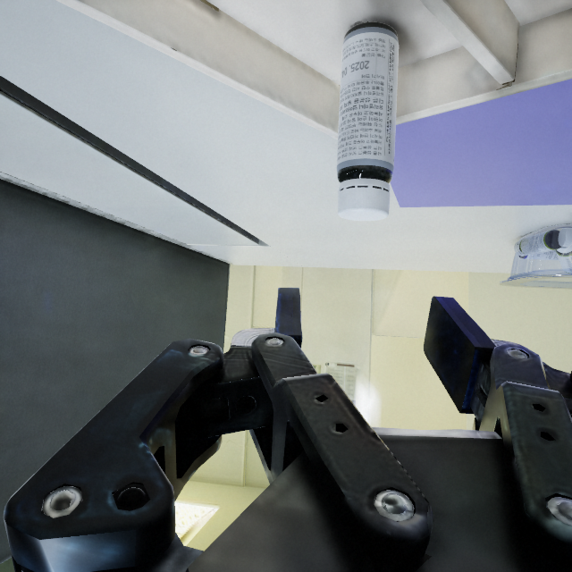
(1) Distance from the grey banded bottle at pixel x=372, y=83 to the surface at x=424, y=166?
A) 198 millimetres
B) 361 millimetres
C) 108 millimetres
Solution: A)
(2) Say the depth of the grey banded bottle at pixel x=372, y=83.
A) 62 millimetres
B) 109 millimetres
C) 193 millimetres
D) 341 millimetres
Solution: C)
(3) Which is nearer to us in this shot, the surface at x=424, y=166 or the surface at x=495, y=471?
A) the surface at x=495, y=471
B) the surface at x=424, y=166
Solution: A)
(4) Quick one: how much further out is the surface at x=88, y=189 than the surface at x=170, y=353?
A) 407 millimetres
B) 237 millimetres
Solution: A)
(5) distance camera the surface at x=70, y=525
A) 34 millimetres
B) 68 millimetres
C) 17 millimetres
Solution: B)
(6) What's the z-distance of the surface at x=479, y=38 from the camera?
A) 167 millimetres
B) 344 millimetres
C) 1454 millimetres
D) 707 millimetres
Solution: A)
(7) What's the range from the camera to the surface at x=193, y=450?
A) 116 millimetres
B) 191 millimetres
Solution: A)
